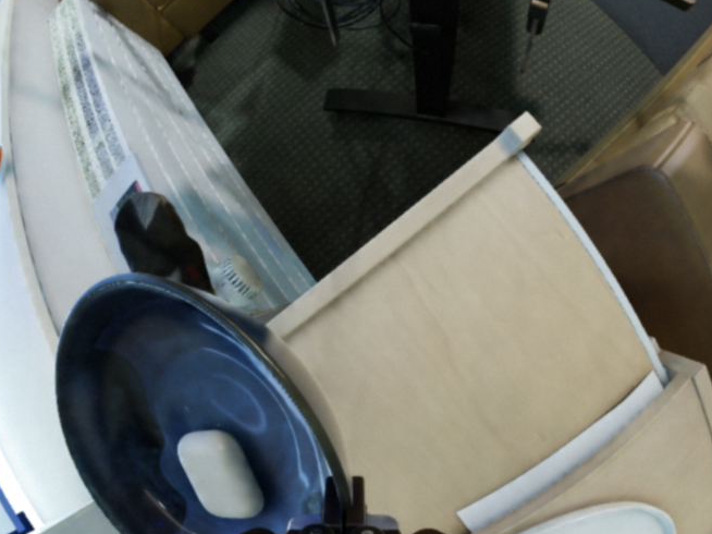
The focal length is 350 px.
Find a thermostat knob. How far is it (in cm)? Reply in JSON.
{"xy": [236, 269], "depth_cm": 40.8}
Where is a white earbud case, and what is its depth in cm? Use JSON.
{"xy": [226, 482], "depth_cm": 15.1}
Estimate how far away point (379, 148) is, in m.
0.99
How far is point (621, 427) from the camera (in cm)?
21.5
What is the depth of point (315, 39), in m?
1.04
